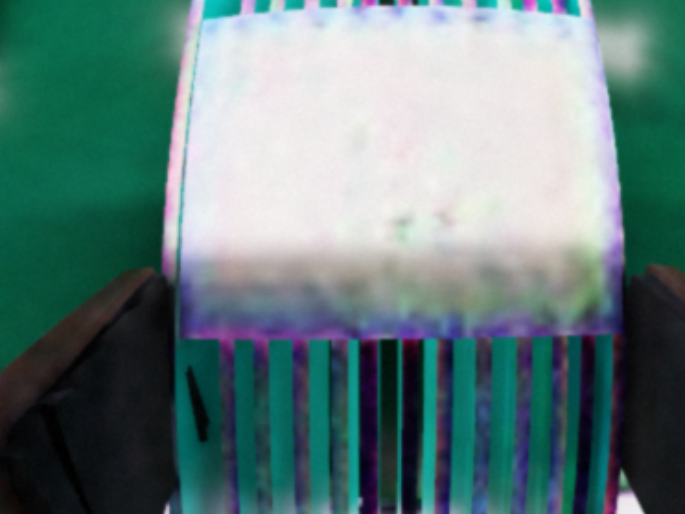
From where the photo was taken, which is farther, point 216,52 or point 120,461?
point 216,52

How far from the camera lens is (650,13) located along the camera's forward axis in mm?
107

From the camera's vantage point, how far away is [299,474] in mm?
62

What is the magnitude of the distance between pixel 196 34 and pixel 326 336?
0.158 ft

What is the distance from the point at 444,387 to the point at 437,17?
0.051 meters

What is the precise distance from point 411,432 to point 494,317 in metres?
0.018

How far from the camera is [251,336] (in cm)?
6.3

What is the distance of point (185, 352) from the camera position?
67 millimetres

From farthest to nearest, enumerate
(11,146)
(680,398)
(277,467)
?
(11,146)
(277,467)
(680,398)

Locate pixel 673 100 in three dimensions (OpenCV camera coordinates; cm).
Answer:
(8.2, -4.1, 10.4)

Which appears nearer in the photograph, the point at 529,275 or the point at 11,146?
the point at 529,275

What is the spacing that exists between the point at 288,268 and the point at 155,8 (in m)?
0.096

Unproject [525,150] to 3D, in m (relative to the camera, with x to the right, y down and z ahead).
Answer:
(0.024, -0.014, 0.063)

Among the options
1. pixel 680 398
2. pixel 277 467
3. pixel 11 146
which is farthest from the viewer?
pixel 11 146

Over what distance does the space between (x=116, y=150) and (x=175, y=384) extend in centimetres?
7.4

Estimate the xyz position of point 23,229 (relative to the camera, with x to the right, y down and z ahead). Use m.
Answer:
(-0.083, -0.008, 0.114)

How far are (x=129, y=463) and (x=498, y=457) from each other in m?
0.051

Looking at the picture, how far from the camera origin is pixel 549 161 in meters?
0.062

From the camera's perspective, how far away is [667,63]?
4.14 inches

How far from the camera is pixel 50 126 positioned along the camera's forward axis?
116 millimetres

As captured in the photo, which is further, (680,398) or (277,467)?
(277,467)

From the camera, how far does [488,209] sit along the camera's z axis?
0.204 ft

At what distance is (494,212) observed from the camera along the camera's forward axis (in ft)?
0.204
